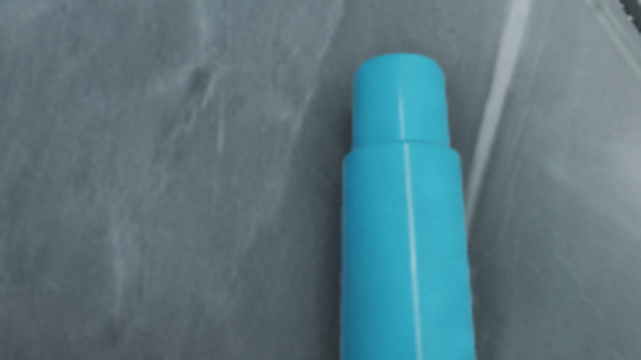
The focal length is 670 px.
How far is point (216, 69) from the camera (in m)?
0.20
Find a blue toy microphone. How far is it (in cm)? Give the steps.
Location: (407, 246)
Endpoints: (340, 339), (474, 339)
Apparent size = 474 - 340 = 134 px
Real size: about 3.1 cm
Depth = focal length * real size / apparent size = 670 * 3.1 / 134 = 15.5 cm
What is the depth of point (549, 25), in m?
0.19
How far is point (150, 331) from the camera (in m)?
0.19
